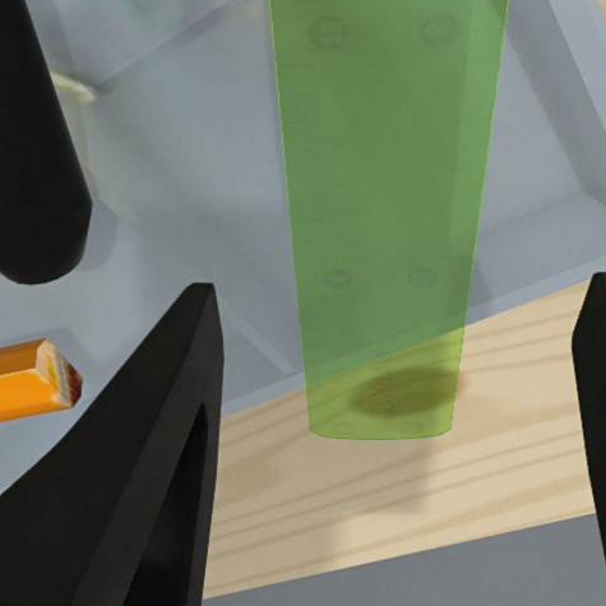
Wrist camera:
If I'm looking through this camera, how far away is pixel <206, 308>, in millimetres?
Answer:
roughly 89mm
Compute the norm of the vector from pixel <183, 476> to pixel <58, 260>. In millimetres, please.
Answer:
roughly 48mm
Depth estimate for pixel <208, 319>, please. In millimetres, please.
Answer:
roughly 91mm
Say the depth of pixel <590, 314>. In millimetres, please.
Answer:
roughly 91mm
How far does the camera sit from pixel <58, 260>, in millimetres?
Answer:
roughly 120mm
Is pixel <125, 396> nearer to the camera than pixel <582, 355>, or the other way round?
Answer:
pixel <125, 396>
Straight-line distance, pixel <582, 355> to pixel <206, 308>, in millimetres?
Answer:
roughly 48mm
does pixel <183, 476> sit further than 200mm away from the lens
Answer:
no
